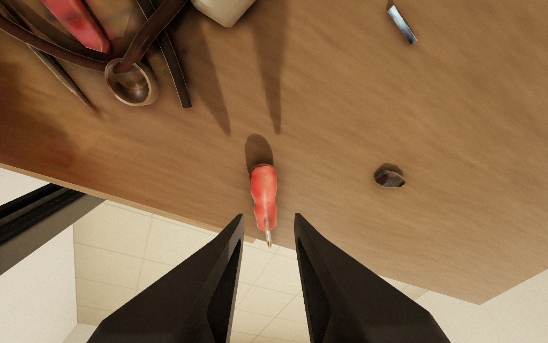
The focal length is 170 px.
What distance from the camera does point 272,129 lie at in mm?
129

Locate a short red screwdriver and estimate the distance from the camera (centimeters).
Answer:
(264, 208), 13.9 centimeters

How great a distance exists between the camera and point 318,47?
106 millimetres

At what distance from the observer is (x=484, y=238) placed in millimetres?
196

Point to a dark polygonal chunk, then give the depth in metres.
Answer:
(382, 178), 0.145 metres

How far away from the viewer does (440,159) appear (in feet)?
0.480

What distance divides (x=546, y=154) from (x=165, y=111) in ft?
1.041

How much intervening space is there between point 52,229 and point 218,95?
0.768 meters

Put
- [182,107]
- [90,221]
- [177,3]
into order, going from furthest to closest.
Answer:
[90,221]
[182,107]
[177,3]

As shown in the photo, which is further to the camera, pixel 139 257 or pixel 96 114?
pixel 139 257

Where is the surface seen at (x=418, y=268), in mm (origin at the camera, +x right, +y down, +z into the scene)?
(186, 124, 218)

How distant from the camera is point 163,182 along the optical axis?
14.6cm

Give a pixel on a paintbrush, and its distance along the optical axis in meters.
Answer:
(81, 21), 0.090 meters

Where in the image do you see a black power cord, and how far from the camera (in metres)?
(184, 92), 0.110 metres

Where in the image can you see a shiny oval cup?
(144, 82)

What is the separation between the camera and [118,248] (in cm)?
122.8

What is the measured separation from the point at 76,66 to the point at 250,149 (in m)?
0.120

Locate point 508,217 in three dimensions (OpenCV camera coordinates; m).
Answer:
(0.251, 0.048, 0.181)

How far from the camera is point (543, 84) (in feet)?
0.399

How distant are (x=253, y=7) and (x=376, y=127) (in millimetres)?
115

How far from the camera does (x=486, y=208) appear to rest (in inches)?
6.87

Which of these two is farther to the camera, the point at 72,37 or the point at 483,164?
the point at 483,164

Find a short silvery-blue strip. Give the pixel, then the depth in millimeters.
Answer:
[406, 30], 101 millimeters
